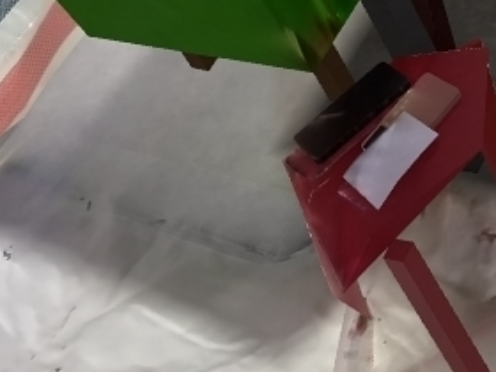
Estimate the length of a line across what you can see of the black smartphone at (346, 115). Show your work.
Real size ≈ 15.9 cm
Edges: (305, 152), (399, 70)
Apparent size = √((399 − 305)² + (152 − 70)²) = 125 px
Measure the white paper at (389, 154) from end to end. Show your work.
Real size ≈ 11.6 cm
Edges: (360, 192), (417, 120)
Apparent size = √((417 − 360)² + (192 − 120)²) = 92 px
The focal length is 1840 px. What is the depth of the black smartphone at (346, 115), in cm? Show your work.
Distance = focal length × real size / apparent size = 1840 × 15.9 / 125 = 234.0 cm
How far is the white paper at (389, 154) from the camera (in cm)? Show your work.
Distance = focal length × real size / apparent size = 1840 × 11.6 / 92 = 232.0 cm
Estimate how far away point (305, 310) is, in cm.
255.1
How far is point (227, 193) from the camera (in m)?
2.735
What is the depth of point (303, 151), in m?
2.315
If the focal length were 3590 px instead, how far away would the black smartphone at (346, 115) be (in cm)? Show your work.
Distance = focal length × real size / apparent size = 3590 × 15.9 / 125 = 456.6 cm
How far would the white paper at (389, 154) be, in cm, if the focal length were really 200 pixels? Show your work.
Distance = focal length × real size / apparent size = 200 × 11.6 / 92 = 25.2 cm
